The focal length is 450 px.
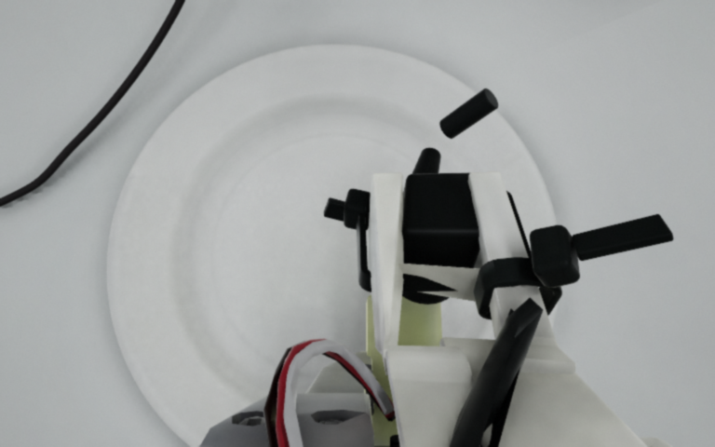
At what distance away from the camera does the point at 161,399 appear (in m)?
0.16

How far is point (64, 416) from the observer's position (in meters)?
0.17

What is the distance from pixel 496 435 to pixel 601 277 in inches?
6.48

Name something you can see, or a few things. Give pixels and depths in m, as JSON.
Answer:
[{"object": "black cable", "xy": [145, 61], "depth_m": 0.176}]

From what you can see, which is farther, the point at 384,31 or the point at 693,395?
the point at 384,31

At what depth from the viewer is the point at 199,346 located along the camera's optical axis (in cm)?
16.8

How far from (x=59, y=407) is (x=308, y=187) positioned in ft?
0.41

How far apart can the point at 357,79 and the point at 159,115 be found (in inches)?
3.43

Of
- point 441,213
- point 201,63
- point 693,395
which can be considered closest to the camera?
point 441,213

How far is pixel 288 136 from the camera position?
0.629ft

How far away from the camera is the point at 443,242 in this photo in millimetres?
71

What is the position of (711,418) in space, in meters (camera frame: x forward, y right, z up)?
(0.168, 0.132, -0.073)

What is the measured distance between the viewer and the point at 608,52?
0.20m

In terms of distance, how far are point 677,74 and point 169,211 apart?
0.23 metres

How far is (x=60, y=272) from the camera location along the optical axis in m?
0.18

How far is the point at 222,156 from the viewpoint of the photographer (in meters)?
0.19

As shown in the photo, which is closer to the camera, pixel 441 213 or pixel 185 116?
pixel 441 213

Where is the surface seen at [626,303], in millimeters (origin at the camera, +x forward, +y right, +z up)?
(177, 106, -31)
